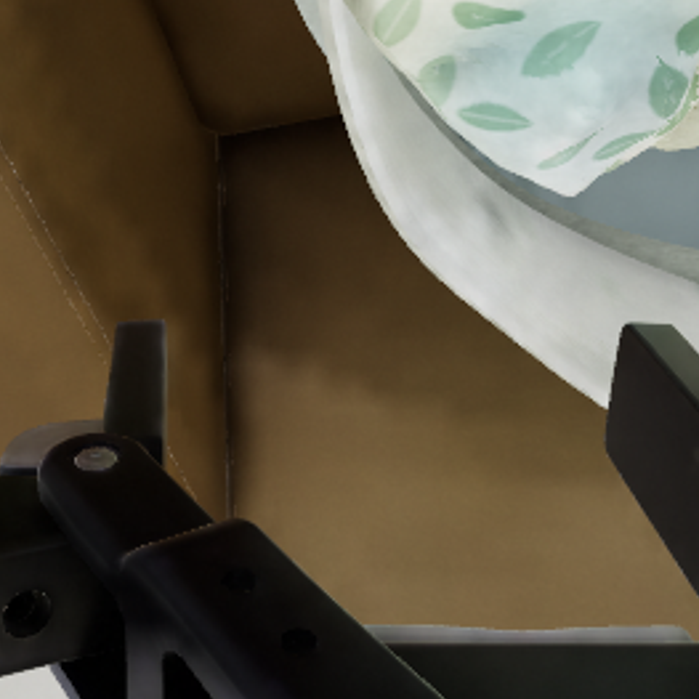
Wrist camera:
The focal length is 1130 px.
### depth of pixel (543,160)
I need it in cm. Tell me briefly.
The depth of pixel (543,160) is 27.2 cm.

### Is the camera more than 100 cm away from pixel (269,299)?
no

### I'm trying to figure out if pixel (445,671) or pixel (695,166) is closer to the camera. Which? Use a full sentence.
In the comparison between pixel (445,671) and pixel (695,166), the closer to the camera is pixel (445,671).

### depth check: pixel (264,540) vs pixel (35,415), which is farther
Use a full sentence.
Looking at pixel (264,540) and pixel (35,415), the one further back is pixel (35,415).

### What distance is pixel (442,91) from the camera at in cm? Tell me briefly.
The depth at pixel (442,91) is 26.3 cm.

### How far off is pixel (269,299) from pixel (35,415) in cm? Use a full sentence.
The vector from pixel (35,415) to pixel (269,299) has a length of 19.3 cm.

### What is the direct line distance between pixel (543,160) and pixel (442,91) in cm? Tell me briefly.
distance from pixel (543,160) to pixel (442,91) is roughly 3.0 cm

